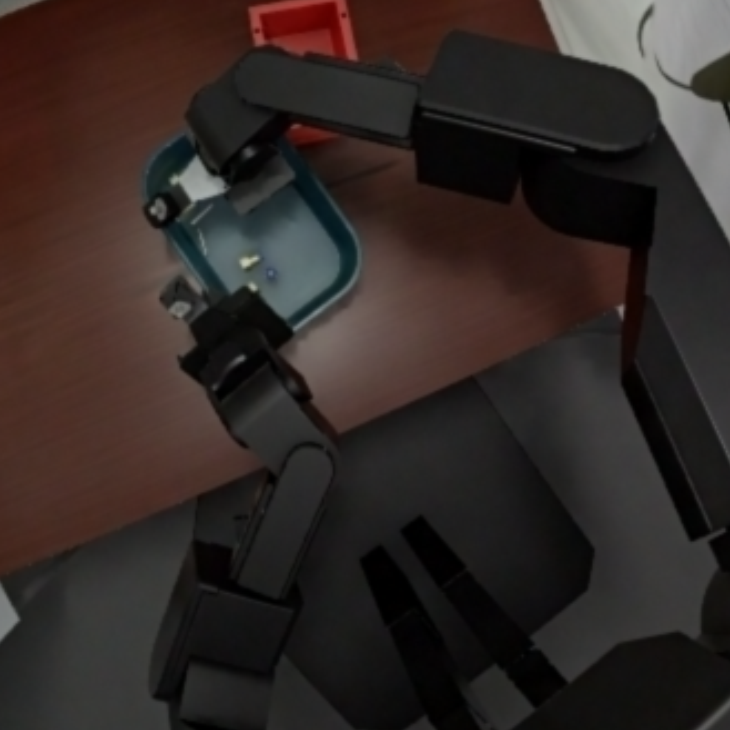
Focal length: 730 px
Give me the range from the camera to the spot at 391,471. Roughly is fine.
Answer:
approx. 1.3 m
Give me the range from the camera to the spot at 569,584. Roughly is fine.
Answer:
approx. 1.4 m
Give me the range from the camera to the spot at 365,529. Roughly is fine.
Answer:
approx. 1.3 m
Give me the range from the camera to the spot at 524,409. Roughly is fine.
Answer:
approx. 1.6 m
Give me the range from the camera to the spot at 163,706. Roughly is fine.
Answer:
approx. 1.5 m
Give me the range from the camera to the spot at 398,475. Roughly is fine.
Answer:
approx. 1.3 m
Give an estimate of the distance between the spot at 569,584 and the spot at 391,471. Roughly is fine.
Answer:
approx. 0.4 m
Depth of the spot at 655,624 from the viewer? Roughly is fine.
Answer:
approx. 1.7 m
